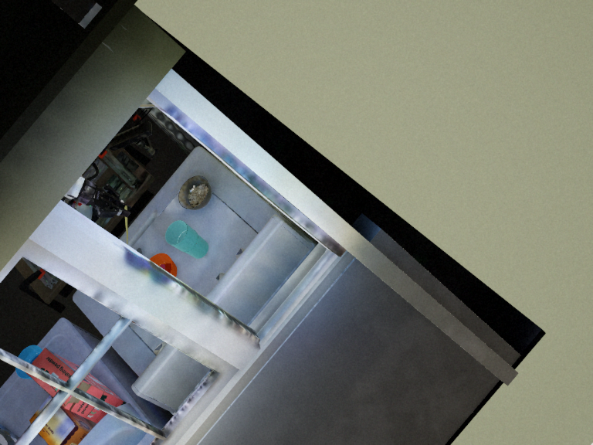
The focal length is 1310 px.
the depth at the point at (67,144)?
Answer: 2.98 meters.
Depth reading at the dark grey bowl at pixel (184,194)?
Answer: 4.37 meters.
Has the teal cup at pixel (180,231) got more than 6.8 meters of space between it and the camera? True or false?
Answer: False.
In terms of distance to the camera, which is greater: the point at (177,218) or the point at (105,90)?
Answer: The point at (177,218).
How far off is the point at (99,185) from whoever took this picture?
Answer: 4.94 meters.
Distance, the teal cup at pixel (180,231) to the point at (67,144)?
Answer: 1.29 meters.
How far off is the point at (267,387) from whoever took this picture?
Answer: 3.83 meters.
